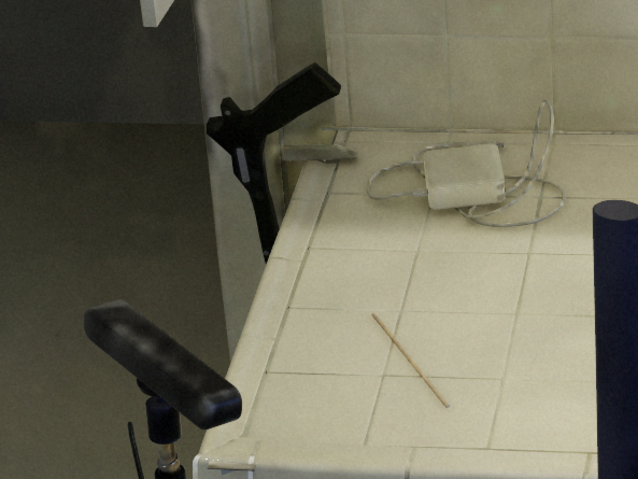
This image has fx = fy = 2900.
(1) Could you work out the distance between the white power adapter at (x=481, y=164) and the charger cable at (x=563, y=198) (metres)? Reply in plain English.
Solution: That's roughly 0.09 meters.
(2) Please work out how wide the white power adapter is. (Unit: metres) Reply in plain English.
Solution: Around 0.08 meters, I'd say.
